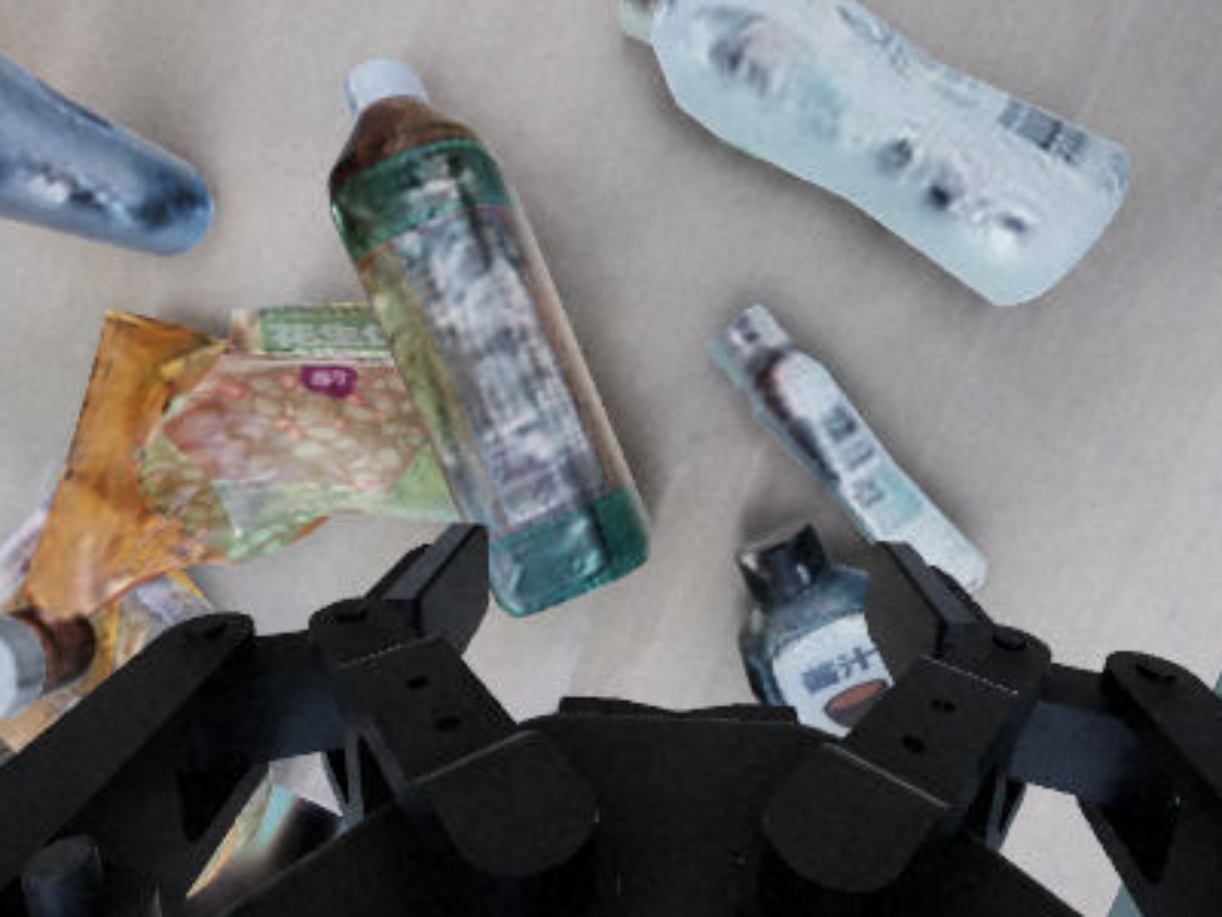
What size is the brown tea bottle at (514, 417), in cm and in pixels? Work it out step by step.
Actual size ≈ 19.0 cm
Endpoints: (379, 100), (589, 592)
Size in pixels = √((589 - 379)² + (592 - 100)²) = 535 px
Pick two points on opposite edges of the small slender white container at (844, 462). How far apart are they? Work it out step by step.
Actual size ≈ 2.8 cm
Endpoints: (821, 484), (873, 436)
Size in pixels = √((873 - 821)² + (484 - 436)²) = 71 px
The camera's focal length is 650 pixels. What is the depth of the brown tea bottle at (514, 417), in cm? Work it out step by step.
Depth = focal length · actual size / size in pixels = 650 · 19.0 / 535 = 23.1 cm
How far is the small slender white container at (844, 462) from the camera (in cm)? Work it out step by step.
Depth = focal length · actual size / size in pixels = 650 · 2.8 / 71 = 25.6 cm
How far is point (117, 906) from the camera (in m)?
0.06
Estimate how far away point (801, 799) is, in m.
0.06
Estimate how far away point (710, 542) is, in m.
0.28
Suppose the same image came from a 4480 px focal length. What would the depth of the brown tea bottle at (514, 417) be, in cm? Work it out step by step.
Depth = focal length · actual size / size in pixels = 4480 · 19.0 / 535 = 159.1 cm
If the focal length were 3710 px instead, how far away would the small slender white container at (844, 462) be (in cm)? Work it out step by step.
Depth = focal length · actual size / size in pixels = 3710 · 2.8 / 71 = 146.3 cm
